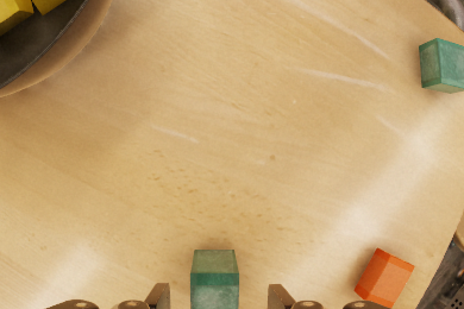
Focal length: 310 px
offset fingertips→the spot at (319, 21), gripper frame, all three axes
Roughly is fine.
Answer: 3 inches right, 7 inches up, 1 inch forward
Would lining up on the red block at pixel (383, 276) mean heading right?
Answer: yes
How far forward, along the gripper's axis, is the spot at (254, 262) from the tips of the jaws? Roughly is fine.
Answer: roughly 2 inches
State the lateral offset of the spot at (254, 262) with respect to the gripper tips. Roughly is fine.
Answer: 1 inch right
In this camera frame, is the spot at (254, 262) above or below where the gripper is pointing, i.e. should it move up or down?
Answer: up
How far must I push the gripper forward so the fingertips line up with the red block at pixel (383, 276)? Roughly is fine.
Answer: roughly 1 inch
